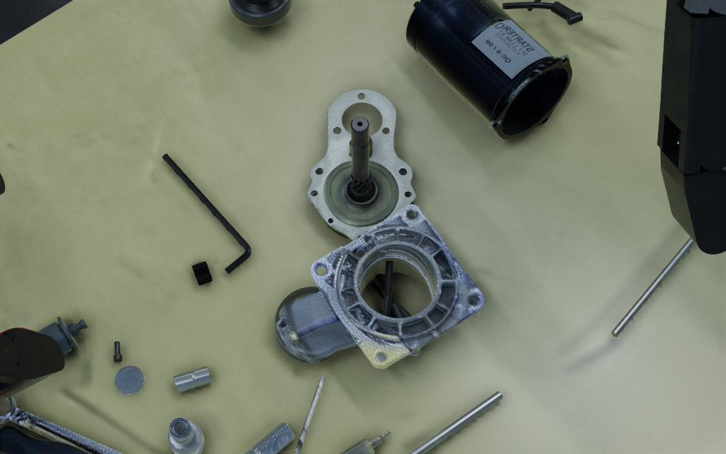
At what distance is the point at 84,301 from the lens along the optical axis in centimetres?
89.8

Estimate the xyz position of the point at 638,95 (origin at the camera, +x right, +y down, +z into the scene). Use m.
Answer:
(0.211, -0.101, 0.967)

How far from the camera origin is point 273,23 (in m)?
0.970

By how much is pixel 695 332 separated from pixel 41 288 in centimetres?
46.4

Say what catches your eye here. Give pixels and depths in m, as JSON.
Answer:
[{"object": "grey cast housing", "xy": [323, 320], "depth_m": 0.845}, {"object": "long silver socket", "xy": [283, 433], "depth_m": 0.842}, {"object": "small silver socket", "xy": [184, 384], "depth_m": 0.860}]

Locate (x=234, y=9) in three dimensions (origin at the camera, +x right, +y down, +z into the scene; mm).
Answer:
(-98, -166, 964)

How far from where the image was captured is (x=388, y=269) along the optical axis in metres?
0.874

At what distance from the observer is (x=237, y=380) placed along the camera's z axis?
873 mm

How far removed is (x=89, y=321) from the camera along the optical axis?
0.892 metres

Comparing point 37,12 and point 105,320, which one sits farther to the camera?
point 37,12

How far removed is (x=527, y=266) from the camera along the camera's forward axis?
2.976ft

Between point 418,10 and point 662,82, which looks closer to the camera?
point 662,82

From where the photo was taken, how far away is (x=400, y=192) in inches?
35.96

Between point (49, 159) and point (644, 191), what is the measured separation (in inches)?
17.47

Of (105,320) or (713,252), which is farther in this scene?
(105,320)

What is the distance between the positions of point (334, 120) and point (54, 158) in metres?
0.212

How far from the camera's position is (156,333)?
0.888 metres

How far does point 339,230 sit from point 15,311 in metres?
0.237
